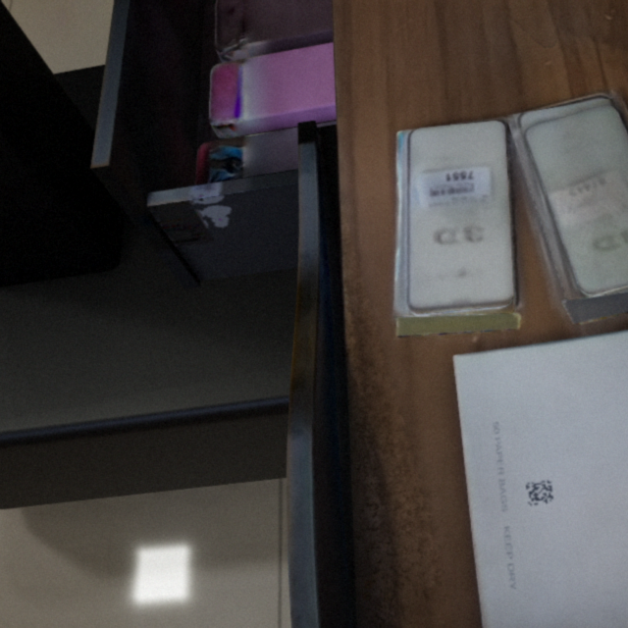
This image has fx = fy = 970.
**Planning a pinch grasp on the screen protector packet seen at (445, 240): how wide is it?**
Roughly 6.8 cm.

